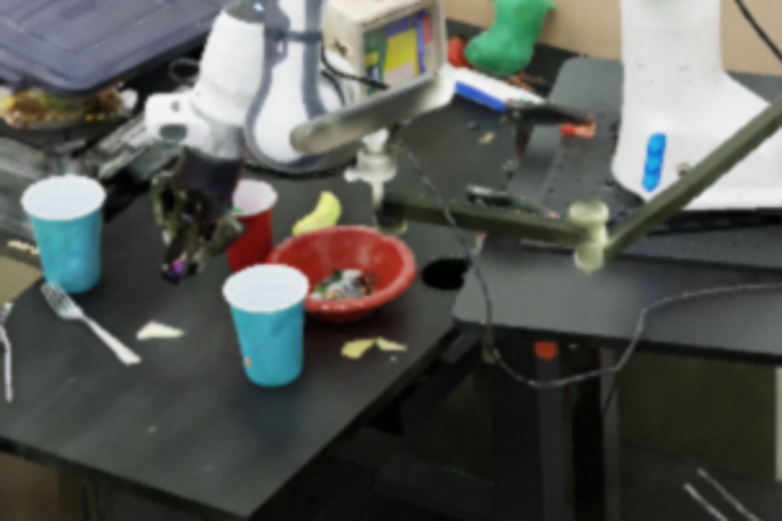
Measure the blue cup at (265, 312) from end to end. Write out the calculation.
True size ≈ 13.9 cm
Endpoints: (265, 265), (265, 385)
Size in the image = 385 - 265 = 120 px
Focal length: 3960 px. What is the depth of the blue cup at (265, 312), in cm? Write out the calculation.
Depth = focal length * true size / size in the image = 3960 * 13.9 / 120 = 458.7 cm
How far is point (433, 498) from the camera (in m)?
5.581
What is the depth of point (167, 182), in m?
4.593
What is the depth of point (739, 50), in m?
5.036
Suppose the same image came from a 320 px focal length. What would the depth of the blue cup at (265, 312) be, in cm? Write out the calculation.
Depth = focal length * true size / size in the image = 320 * 13.9 / 120 = 37.1 cm
